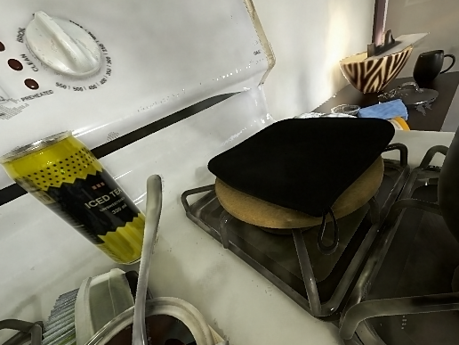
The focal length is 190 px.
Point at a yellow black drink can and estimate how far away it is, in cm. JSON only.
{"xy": [53, 180], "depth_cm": 15.4}
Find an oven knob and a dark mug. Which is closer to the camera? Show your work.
Oven knob: pixel (78, 50), depth ~ 18.1 cm
Dark mug: pixel (431, 62), depth ~ 81.3 cm
Compare the depths: 18.1 < 81.3
Closer: oven knob
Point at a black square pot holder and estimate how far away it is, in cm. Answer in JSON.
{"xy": [308, 168], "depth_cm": 18.2}
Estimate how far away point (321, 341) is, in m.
0.126
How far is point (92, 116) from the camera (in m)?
0.206
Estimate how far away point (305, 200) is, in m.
0.147
